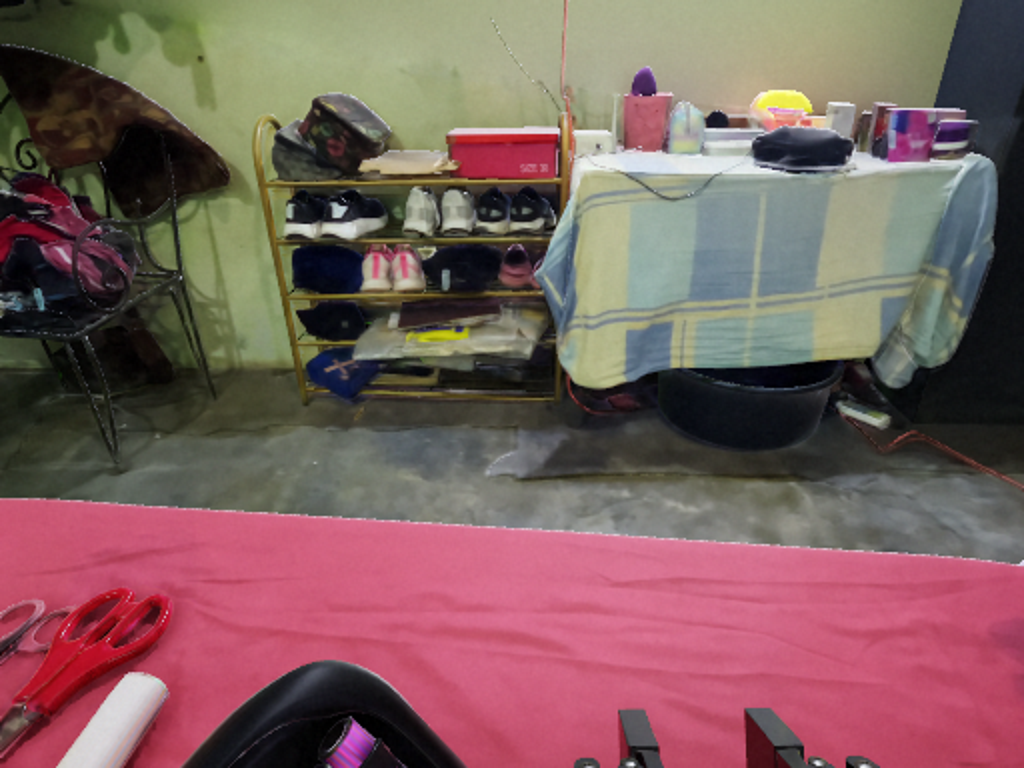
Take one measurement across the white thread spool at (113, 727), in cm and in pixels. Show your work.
Real size ~ 2.2 cm
Opposite edges: (94, 714), (137, 745)
Size in the image = sqrt((137 - 94)**2 + (745 - 714)**2) = 53 px
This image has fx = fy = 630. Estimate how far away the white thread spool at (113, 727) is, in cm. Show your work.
Distance from the camera = focal length * real size / size in the image = 630 * 2.2 / 53 = 26.2 cm
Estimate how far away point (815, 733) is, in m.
0.27
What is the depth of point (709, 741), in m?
0.27
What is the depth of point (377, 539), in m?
0.39
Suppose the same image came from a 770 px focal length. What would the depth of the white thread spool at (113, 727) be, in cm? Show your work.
Distance from the camera = focal length * real size / size in the image = 770 * 2.2 / 53 = 32.0 cm
